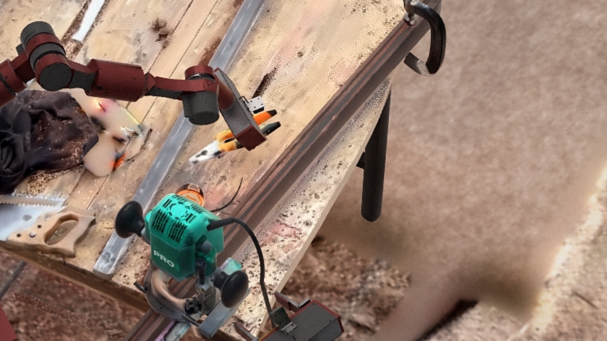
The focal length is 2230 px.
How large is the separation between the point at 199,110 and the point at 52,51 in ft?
1.00

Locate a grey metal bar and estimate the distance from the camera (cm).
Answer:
(141, 196), 451.2 cm

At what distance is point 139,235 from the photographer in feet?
14.01

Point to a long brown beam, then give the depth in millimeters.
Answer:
[297,153], 4526 millimeters

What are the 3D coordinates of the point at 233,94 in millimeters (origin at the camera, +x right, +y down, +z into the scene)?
(-139, -152, 4441)

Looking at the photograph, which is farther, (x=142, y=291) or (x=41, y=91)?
(x=41, y=91)

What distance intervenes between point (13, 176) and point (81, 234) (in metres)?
0.20

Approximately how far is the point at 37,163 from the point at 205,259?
567 mm

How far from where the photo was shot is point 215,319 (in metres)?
4.28

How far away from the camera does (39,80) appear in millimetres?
4134

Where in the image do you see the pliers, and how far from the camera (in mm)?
(199, 157), 4551 mm

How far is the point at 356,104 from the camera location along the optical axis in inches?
182.61

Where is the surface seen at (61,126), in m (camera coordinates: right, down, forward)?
(-0.498, -0.090, 4.597)

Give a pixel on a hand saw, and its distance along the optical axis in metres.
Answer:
[23, 218], 4.488 metres

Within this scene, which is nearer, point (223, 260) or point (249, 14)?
point (223, 260)

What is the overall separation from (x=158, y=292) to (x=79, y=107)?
52.7cm

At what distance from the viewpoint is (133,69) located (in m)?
4.20

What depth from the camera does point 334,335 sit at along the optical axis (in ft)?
13.37

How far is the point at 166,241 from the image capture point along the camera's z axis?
13.544ft

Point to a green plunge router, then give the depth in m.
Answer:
(175, 256), 4.144 m

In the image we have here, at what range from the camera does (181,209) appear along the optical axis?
4.12m
